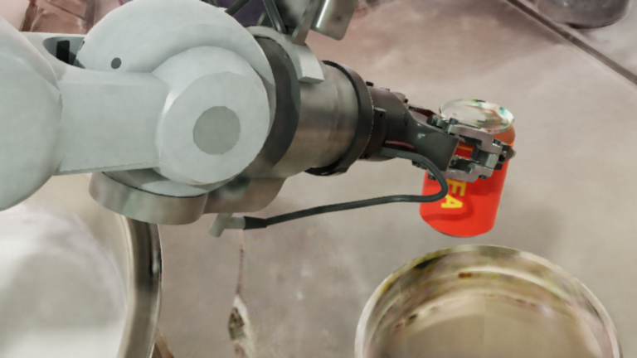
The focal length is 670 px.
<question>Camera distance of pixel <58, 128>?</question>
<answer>254 mm</answer>
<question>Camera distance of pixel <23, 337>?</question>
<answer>641 mm</answer>
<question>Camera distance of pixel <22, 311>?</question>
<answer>663 mm</answer>
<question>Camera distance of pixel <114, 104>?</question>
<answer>266 mm</answer>
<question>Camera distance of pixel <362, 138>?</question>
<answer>391 mm</answer>
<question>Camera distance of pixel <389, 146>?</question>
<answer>430 mm</answer>
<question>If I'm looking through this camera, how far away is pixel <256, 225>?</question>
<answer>423 mm</answer>
